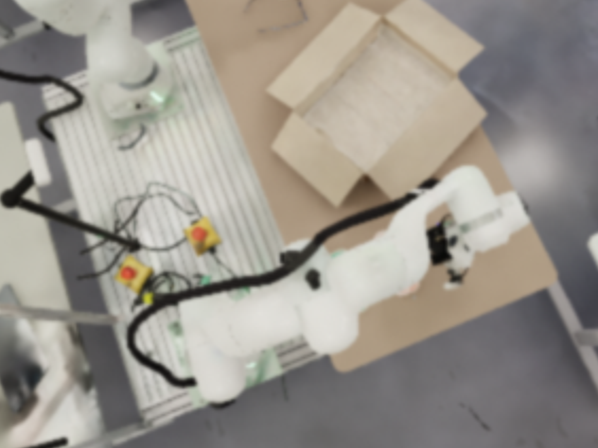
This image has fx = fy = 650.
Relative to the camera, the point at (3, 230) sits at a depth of 195 centimeters.
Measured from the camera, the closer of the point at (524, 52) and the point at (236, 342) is the point at (236, 342).
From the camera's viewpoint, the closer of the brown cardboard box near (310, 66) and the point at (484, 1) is the brown cardboard box near (310, 66).
